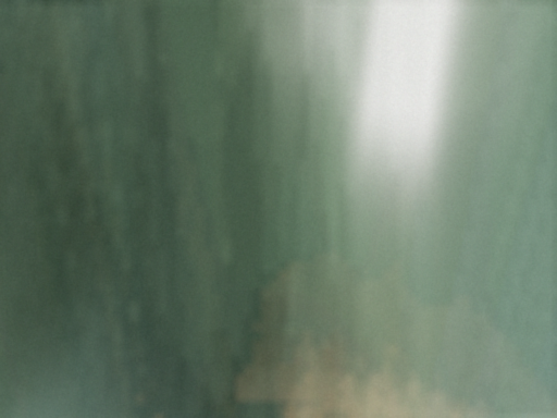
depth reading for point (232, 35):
84 millimetres
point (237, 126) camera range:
91 millimetres
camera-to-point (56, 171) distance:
72 millimetres
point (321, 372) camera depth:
122 millimetres
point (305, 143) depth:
95 millimetres
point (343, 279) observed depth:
110 millimetres
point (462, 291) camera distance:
102 millimetres
